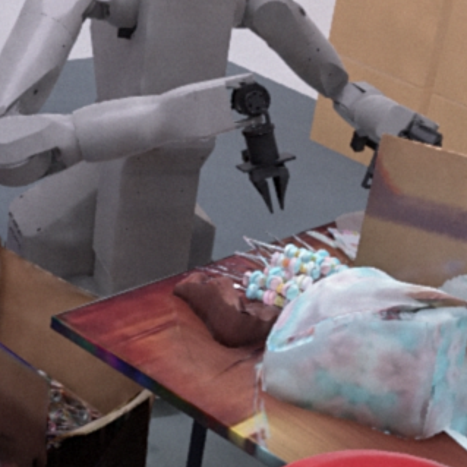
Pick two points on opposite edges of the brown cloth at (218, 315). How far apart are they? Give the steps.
Actual size ≈ 8.4 cm
Opposite edges: (209, 332), (235, 288)
Size in the image = √((235 - 209)² + (332 - 288)²) = 51 px
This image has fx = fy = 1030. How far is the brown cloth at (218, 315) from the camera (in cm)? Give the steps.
Distance from the camera = focal length × actual size / size in the image = 1030 × 8.4 / 51 = 169.6 cm
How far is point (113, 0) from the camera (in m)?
2.070
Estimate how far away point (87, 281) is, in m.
2.480
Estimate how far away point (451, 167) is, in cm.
181.5
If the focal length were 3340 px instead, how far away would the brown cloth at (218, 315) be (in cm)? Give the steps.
Distance from the camera = focal length × actual size / size in the image = 3340 × 8.4 / 51 = 550.1 cm
